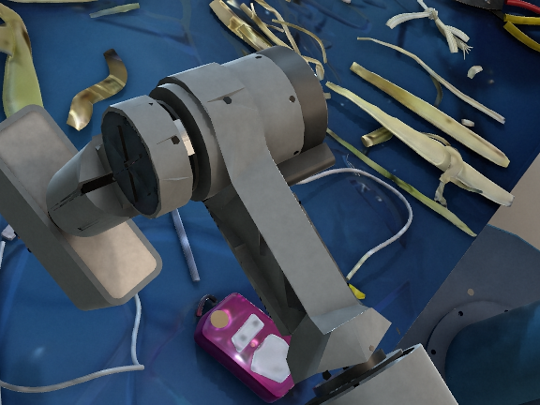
Prompt: I need to know: is the brown leaf strip @ (112, 85) nearer the camera than the scissors @ (496, 5) is?
Response: Yes

Prompt: Figure out whether the long green leaf @ (17, 69) or the white charging cable @ (35, 389) is nearer the camera.
Response: the white charging cable

Prompt: Say which is nearer to the lens: the pale leaf strip @ (445, 123) or point (187, 113).
Response: That's point (187, 113).

Prompt: Tell me the distance between the camera and point (263, 61). Answer in cm.
Response: The depth is 39.6 centimeters.

Prompt: Is point (118, 283) nearer than 90 centimeters to the camera or not?
Response: Yes

Prompt: Is it point (499, 306) or point (159, 225) that's farther from the camera?
Response: I think point (499, 306).

